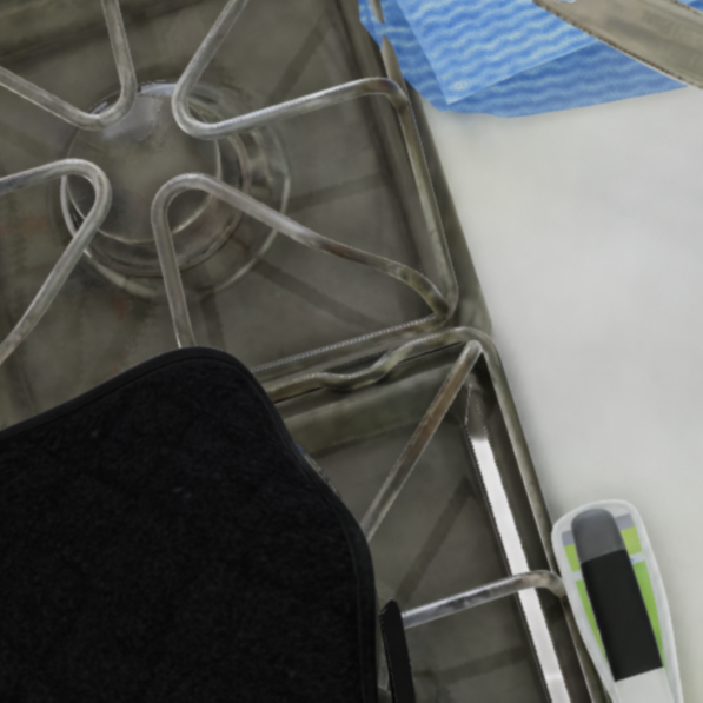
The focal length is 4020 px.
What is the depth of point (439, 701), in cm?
163.2
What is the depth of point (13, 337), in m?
1.659
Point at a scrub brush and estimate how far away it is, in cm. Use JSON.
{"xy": [615, 634], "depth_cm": 153.6}
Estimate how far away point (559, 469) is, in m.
1.632
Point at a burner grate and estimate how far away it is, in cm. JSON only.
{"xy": [180, 95], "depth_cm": 167.6}
